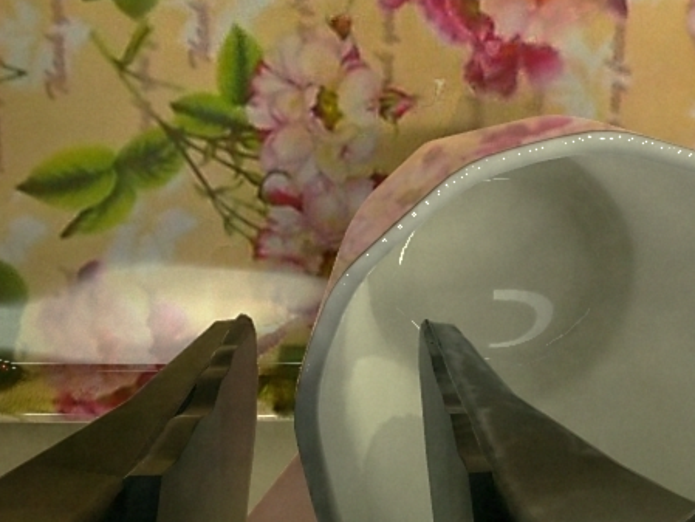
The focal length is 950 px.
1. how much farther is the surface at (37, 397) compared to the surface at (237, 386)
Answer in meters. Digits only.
0.114
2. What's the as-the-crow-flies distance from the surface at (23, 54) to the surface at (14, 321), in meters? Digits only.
0.067
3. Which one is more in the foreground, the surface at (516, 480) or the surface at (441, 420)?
surface at (516, 480)
